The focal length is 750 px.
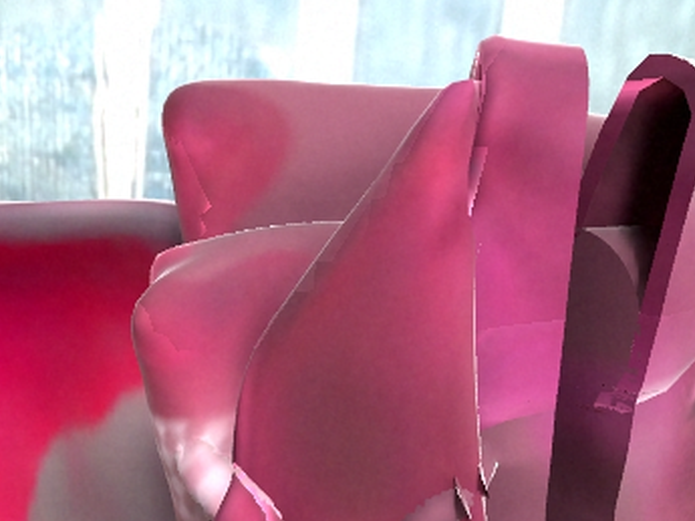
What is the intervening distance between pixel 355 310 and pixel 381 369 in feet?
0.039

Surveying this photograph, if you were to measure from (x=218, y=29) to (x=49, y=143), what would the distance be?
8.0cm

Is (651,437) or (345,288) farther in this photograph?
(651,437)

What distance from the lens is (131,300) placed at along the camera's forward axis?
0.269m

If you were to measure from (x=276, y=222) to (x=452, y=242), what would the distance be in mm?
59

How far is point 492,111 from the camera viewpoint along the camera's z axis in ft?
0.433

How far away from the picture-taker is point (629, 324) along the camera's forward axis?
0.159 metres

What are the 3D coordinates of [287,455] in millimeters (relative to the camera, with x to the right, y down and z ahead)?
(-12, 38, 144)

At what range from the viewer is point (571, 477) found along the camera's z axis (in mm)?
171

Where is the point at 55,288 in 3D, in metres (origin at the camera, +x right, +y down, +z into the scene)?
(-0.106, 0.011, 0.274)

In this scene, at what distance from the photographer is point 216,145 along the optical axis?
185 mm

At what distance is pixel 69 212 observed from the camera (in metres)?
0.255

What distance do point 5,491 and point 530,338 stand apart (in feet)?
0.699

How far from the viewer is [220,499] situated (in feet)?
0.451

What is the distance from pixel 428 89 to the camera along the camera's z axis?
19.5 centimetres

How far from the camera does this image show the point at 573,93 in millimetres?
135

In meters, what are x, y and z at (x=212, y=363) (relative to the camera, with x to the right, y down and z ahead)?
(-0.027, 0.021, 0.151)

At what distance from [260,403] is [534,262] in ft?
0.198

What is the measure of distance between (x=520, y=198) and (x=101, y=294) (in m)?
0.182
